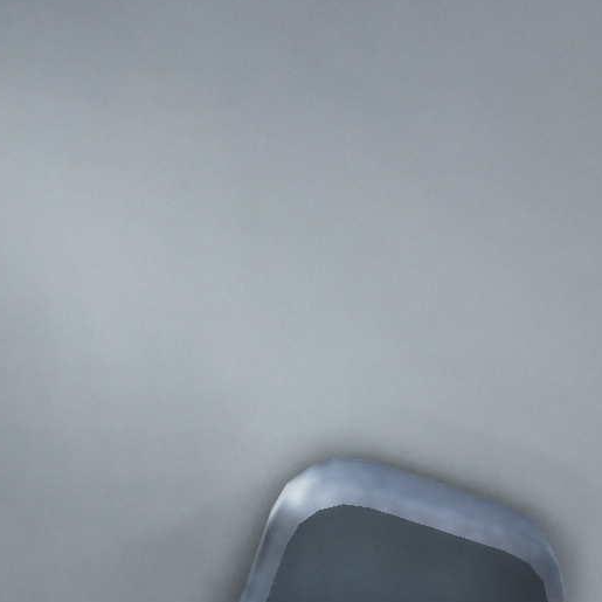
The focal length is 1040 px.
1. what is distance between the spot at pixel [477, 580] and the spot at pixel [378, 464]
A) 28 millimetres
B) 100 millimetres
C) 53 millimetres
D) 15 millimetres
D
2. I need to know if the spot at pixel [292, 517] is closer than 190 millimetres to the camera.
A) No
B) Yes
B
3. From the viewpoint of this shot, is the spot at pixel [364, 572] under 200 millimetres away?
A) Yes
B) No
A
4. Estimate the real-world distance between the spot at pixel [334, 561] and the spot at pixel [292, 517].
6 millimetres
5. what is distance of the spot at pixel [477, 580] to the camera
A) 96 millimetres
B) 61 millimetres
A
